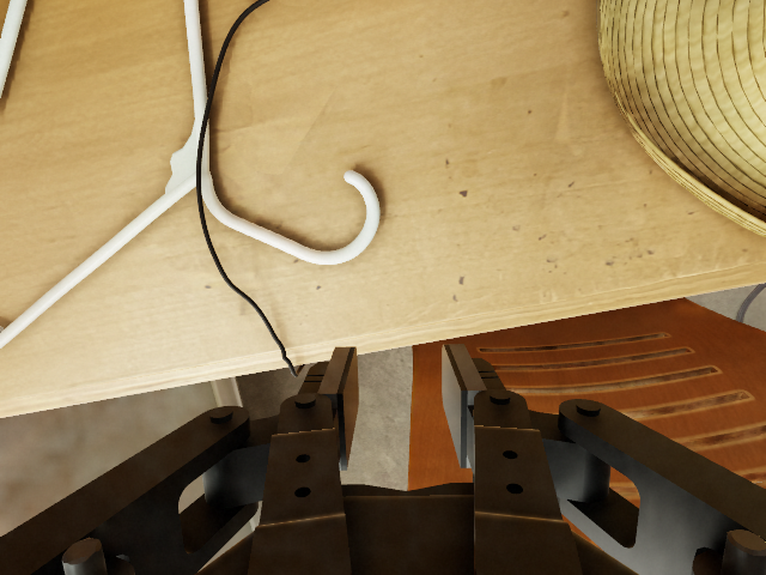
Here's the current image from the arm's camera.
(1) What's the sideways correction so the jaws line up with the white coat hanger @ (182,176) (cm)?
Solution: Left by 12.2 centimetres.
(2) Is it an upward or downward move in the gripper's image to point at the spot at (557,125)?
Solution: Up.
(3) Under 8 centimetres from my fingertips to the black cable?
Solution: No.
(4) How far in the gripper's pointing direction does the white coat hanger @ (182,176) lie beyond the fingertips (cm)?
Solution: Around 13.2 centimetres.
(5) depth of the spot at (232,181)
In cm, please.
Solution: Around 27.2 centimetres.
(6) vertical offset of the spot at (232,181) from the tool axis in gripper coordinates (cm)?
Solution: Up by 6.1 centimetres.
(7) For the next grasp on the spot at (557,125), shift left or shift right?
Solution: Right.
